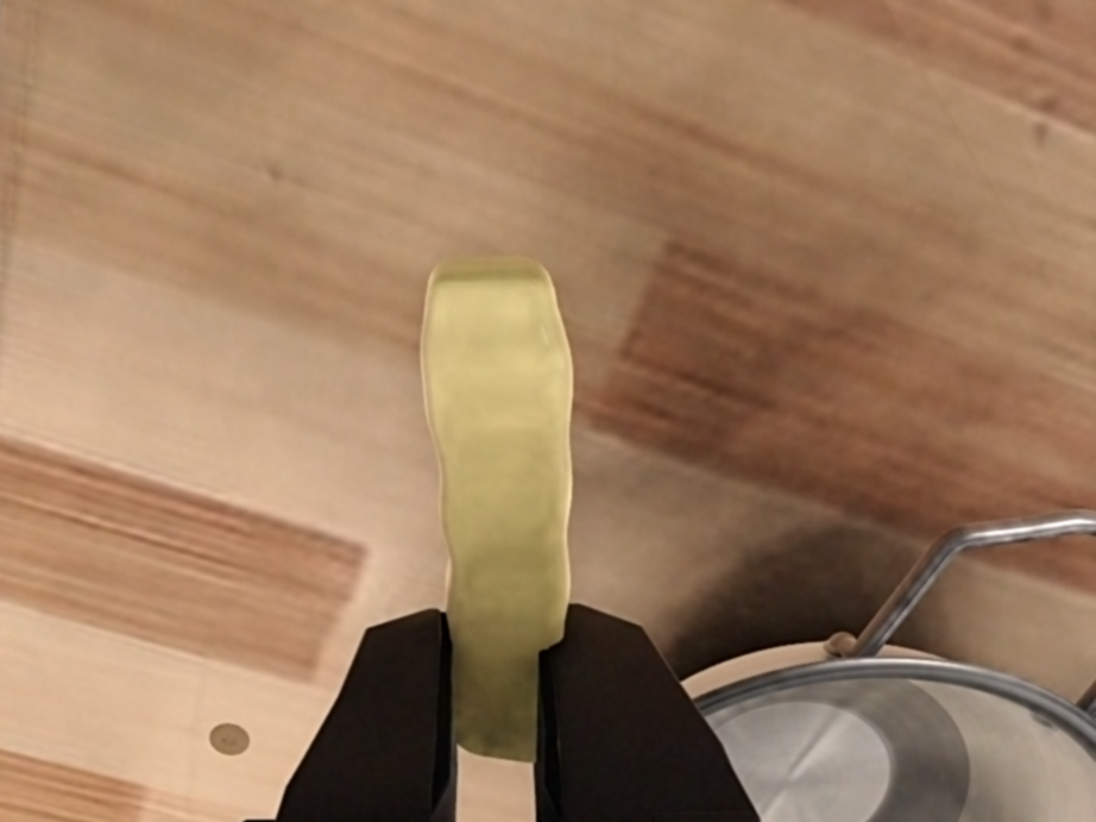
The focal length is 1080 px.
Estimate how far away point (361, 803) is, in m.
0.091
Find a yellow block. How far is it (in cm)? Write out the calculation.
Position in the image: (486, 422)
Endpoints: (438, 509), (569, 509)
Size in the image = 569 - 438 = 131 px
Real size ~ 1.3 cm
Depth = focal length * real size / size in the image = 1080 * 1.3 / 131 = 10.7 cm
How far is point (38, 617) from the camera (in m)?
0.177
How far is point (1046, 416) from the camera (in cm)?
16.0
